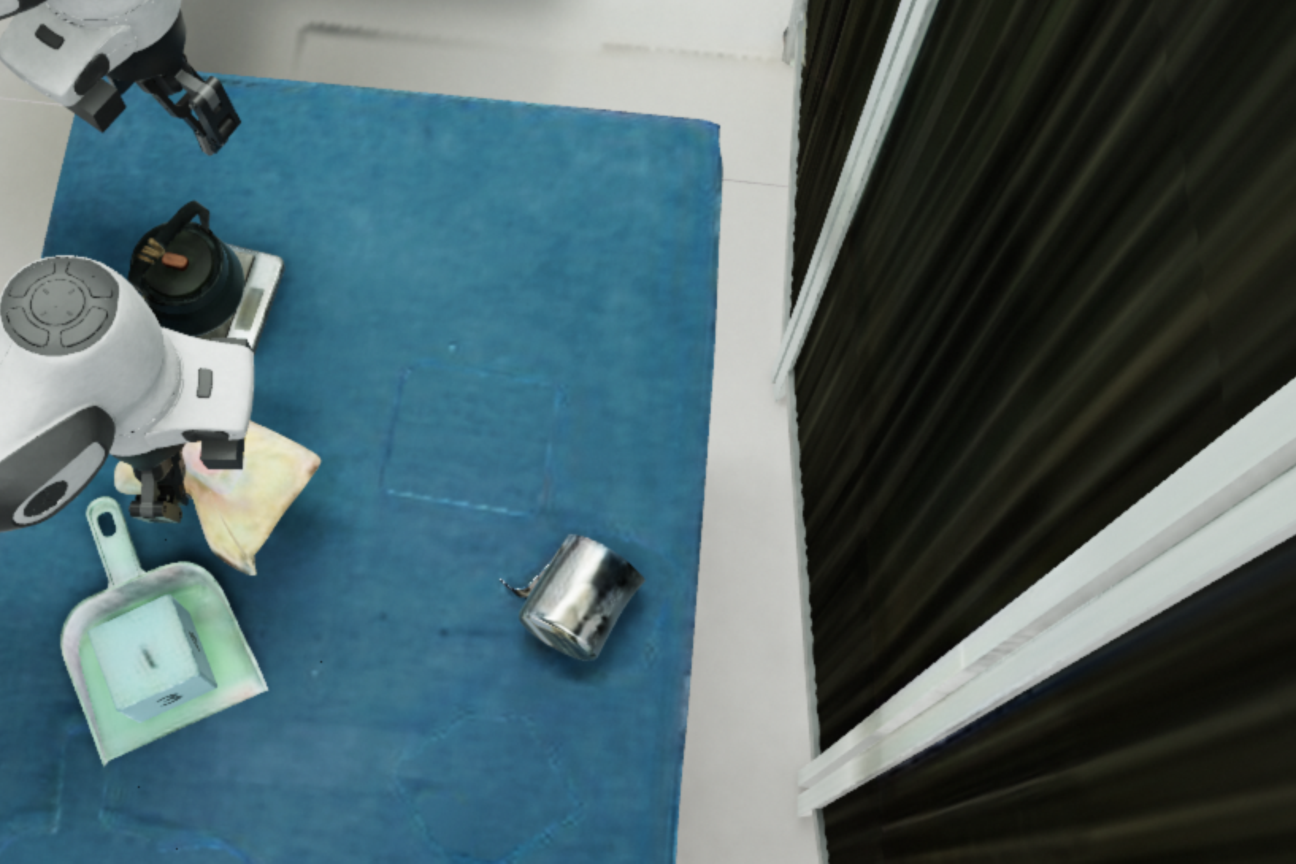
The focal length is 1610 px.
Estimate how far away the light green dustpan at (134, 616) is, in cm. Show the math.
Real size ≈ 19.2 cm
Edge pixels: (86, 512), (185, 725)
Size in the image = √((185 - 86)² + (725 - 512)²) = 235 px
Distance from the camera = focal length × real size / size in the image = 1610 × 19.2 / 235 = 131.5 cm
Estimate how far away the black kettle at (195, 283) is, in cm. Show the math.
Real size ≈ 9.9 cm
Edge pixels: (155, 226), (223, 323)
Size in the image = √((223 - 155)² + (323 - 226)²) = 118 px
Distance from the camera = focal length × real size / size in the image = 1610 × 9.9 / 118 = 135.1 cm
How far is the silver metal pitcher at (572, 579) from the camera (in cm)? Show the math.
Real size ≈ 9.2 cm
Edge pixels: (537, 637), (596, 542)
Size in the image = √((596 - 537)² + (637 - 542)²) = 112 px
Distance from the camera = focal length × real size / size in the image = 1610 × 9.2 / 112 = 132.2 cm
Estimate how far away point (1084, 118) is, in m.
0.924
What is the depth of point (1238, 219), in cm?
72.4
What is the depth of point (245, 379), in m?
1.111
